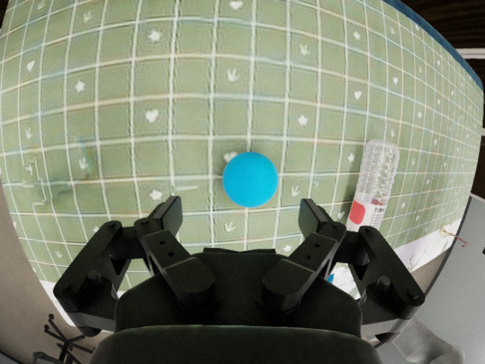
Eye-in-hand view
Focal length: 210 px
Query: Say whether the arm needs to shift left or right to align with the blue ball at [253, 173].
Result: right
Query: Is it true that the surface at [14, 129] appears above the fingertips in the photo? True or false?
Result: true
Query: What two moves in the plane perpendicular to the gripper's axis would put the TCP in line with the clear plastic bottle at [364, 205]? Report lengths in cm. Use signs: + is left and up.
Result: (-18.5, -5.5)
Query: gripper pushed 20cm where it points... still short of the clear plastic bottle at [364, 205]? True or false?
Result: false
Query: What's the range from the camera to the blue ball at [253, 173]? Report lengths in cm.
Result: 20.6
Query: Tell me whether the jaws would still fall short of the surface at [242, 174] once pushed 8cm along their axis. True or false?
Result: false
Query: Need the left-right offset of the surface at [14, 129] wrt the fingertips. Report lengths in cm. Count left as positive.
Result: 33.5
